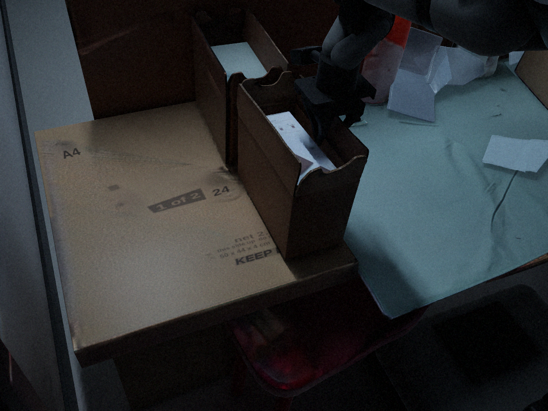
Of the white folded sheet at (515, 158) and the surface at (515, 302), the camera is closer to the white folded sheet at (515, 158).
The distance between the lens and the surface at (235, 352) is 115.9 cm.
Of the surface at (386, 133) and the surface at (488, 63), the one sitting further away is the surface at (488, 63).
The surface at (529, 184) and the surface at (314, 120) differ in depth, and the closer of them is the surface at (314, 120).
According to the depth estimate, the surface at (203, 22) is 90.4 cm from the camera.
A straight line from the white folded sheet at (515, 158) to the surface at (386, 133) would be 27.2 cm long.
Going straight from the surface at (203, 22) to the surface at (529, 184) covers 72.5 cm.
